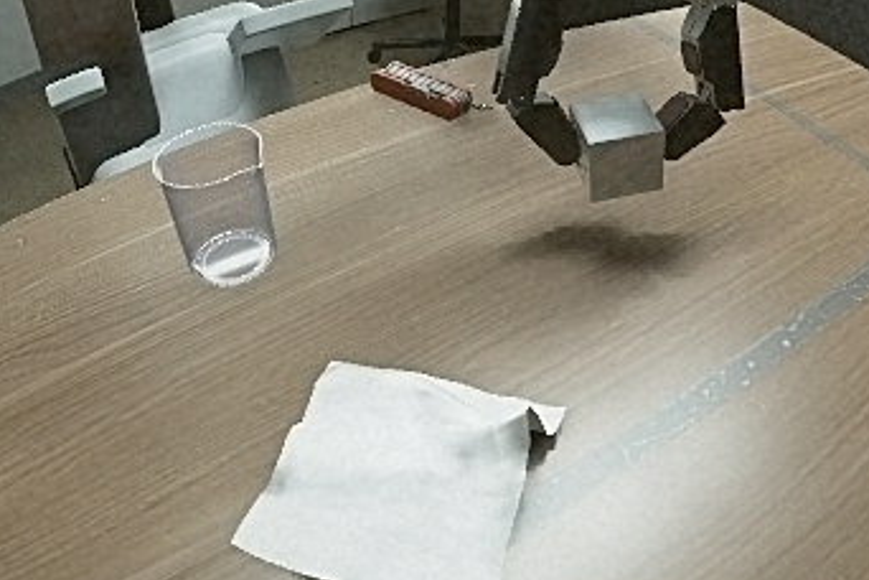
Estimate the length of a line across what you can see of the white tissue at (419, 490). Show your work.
Real size ≈ 13.1 cm
Edges: (284, 446), (512, 520)
Size in pixels = √((512 - 284)² + (520 - 446)²) = 240 px
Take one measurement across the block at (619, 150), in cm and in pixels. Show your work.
Real size ≈ 7.1 cm
Edges: (611, 97), (627, 195)
Size in pixels = √((627 - 611)² + (195 - 97)²) = 99 px
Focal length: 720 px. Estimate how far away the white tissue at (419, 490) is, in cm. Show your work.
Distance = focal length · real size / size in pixels = 720 · 13.1 / 240 = 39.3 cm
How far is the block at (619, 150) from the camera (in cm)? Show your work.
Distance = focal length · real size / size in pixels = 720 · 7.1 / 99 = 51.6 cm
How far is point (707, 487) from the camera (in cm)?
39.9
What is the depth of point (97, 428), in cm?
39.6
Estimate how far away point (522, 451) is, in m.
0.382
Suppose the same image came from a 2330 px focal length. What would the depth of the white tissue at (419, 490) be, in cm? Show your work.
Distance = focal length · real size / size in pixels = 2330 · 13.1 / 240 = 127.2 cm
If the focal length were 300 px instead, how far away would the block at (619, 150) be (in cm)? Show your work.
Distance = focal length · real size / size in pixels = 300 · 7.1 / 99 = 21.5 cm
